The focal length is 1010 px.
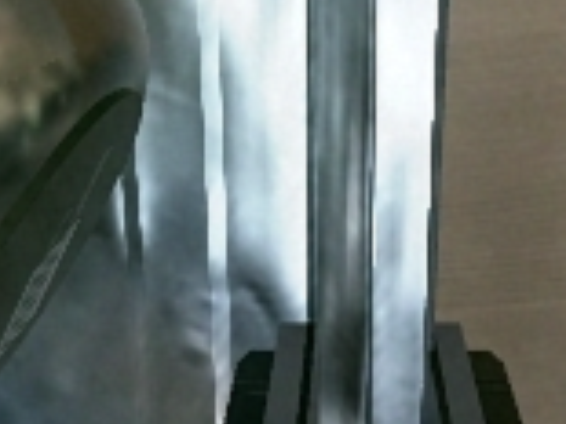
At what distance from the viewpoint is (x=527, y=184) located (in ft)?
1.12

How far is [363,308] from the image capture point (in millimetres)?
170

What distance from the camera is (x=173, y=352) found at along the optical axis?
0.644 ft

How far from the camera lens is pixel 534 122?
33.4cm

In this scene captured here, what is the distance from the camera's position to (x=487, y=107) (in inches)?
13.18

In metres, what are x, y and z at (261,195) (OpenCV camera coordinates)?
(-0.004, -0.003, 0.181)

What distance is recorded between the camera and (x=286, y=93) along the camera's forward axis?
173 mm

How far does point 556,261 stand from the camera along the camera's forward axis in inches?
13.83

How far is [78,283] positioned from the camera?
0.20m

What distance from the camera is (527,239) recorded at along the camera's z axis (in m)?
0.35
